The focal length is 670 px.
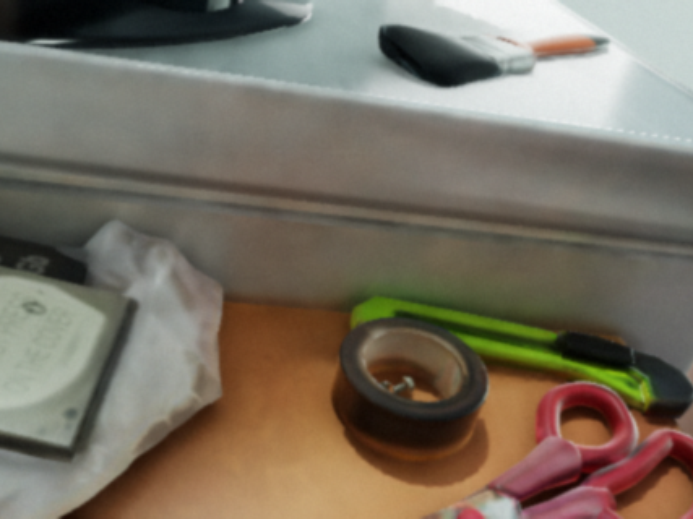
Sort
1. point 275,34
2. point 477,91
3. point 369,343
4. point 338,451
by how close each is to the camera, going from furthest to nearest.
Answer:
1. point 275,34
2. point 477,91
3. point 369,343
4. point 338,451

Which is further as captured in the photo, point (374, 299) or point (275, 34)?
point (275, 34)

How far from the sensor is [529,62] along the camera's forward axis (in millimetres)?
356

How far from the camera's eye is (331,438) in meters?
0.253

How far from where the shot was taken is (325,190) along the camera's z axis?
11.53 inches

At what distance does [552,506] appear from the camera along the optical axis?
0.759ft

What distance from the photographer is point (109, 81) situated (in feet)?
0.847

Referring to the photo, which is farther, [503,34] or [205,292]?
[503,34]

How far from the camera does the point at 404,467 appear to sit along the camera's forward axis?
0.813 feet

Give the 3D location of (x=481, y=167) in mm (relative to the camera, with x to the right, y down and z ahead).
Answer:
(59, -40, 293)

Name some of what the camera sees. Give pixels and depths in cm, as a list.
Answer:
- white plastic bag [187, 312]: 27.1 cm
- silver hard drive [41, 331]: 23.4 cm
- black tape roll [451, 416]: 24.3 cm
- orange handled paintbrush [456, 59]: 31.8 cm
- red scissors [617, 471]: 25.0 cm

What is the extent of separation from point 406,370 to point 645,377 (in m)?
0.107

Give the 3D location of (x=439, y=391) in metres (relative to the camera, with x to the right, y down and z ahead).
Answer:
(0.039, 0.056, 0.286)

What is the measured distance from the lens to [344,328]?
311 mm

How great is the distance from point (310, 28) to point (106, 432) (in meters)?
0.238

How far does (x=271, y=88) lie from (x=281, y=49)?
5.8cm

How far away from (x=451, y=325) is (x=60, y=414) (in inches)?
6.70

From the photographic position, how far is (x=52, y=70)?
0.833ft
